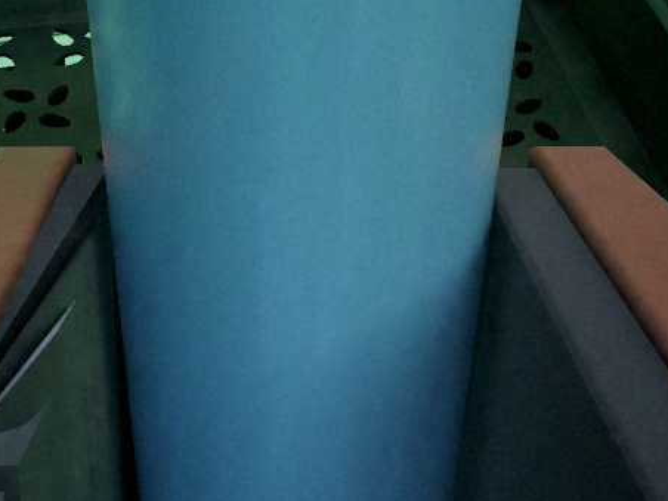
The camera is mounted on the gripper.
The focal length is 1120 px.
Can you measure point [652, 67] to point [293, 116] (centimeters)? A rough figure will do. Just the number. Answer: 22
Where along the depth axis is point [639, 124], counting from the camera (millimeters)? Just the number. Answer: 255
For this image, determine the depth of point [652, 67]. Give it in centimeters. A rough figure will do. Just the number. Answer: 25
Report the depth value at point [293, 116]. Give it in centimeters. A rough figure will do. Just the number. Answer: 4
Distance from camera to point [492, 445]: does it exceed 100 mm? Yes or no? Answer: No
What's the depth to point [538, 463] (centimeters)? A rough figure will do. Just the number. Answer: 5
